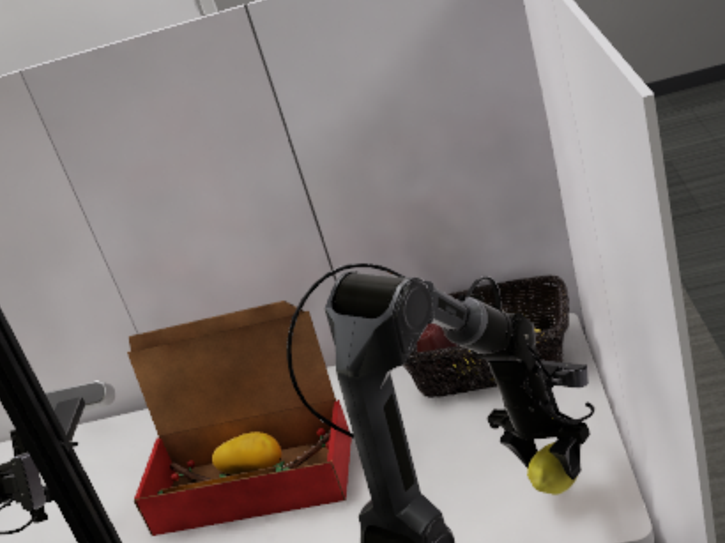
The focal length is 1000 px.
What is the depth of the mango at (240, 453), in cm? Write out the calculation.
Real span ≈ 11.4 cm
Edge pixels: (212, 459), (279, 446)
Apparent span = √((279 − 212)² + (459 − 446)²) = 68 px
Distance from the camera = focal length × real span ÷ apparent span = 1000 × 11.4 ÷ 68 = 167.6 cm
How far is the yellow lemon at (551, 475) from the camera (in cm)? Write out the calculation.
Real span ≈ 5.9 cm
Edge pixels: (535, 454), (563, 491)
Apparent span = √((563 − 535)² + (491 − 454)²) = 46 px
Distance from the camera = focal length × real span ÷ apparent span = 1000 × 5.9 ÷ 46 = 128.3 cm
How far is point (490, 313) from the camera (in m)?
1.17
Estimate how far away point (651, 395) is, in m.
1.07
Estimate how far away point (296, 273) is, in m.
1.76
